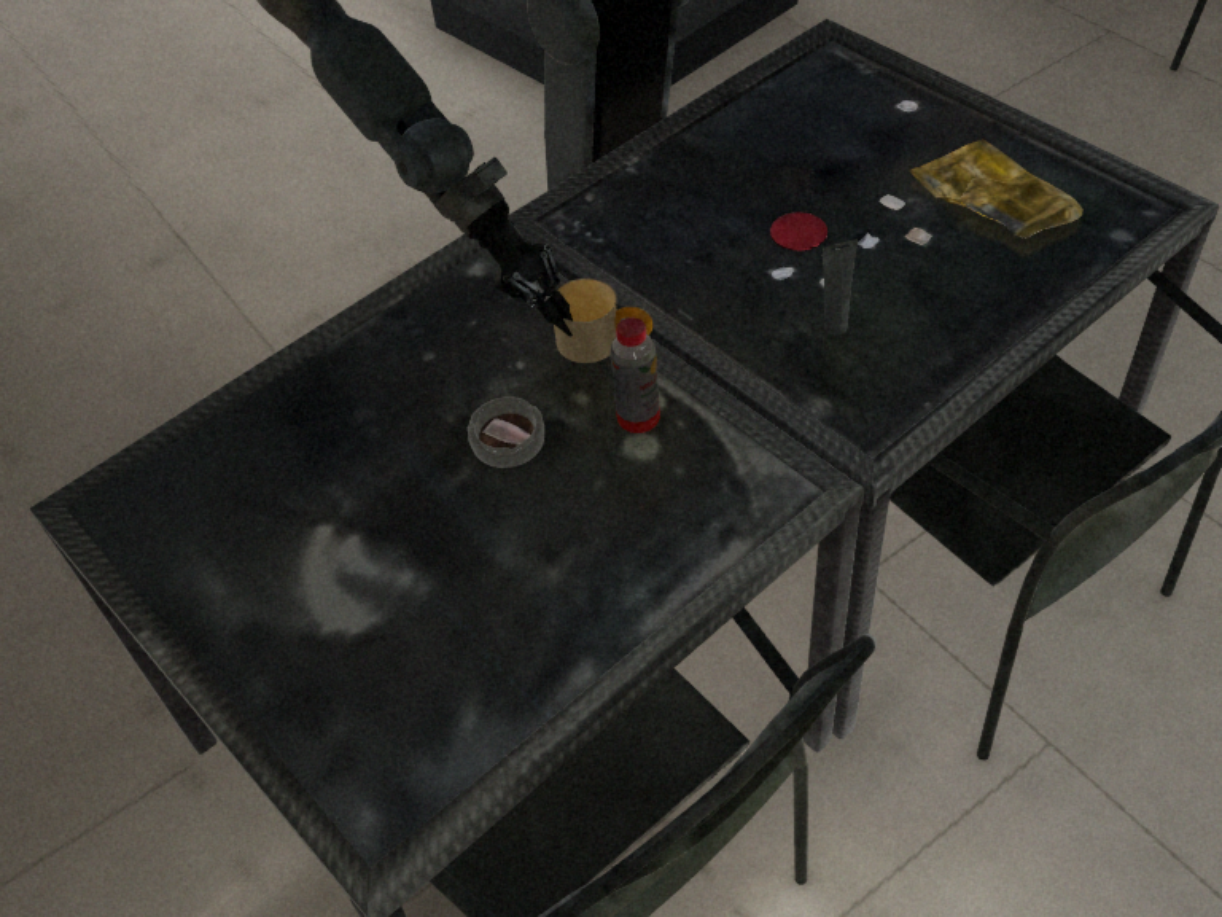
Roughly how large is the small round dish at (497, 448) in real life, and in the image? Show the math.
True span ~ 10.5 cm
Edges: (467, 432), (543, 432)
Apparent span = 543 - 467 = 76 px
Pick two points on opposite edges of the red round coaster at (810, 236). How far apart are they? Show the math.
True span ~ 9.0 cm
Edges: (770, 230), (826, 230)
Apparent span = 826 - 770 = 56 px
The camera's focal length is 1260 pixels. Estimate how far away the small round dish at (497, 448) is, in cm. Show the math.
Distance from the camera = focal length * true span / apparent span = 1260 * 10.5 / 76 = 174.1 cm
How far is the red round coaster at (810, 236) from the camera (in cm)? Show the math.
Distance from the camera = focal length * true span / apparent span = 1260 * 9.0 / 56 = 202.5 cm
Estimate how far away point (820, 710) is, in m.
1.326
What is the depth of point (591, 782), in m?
1.722
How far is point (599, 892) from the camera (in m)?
1.205
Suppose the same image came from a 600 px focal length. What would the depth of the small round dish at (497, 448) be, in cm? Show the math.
Distance from the camera = focal length * true span / apparent span = 600 * 10.5 / 76 = 82.9 cm
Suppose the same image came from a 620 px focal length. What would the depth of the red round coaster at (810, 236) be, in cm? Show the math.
Distance from the camera = focal length * true span / apparent span = 620 * 9.0 / 56 = 99.6 cm
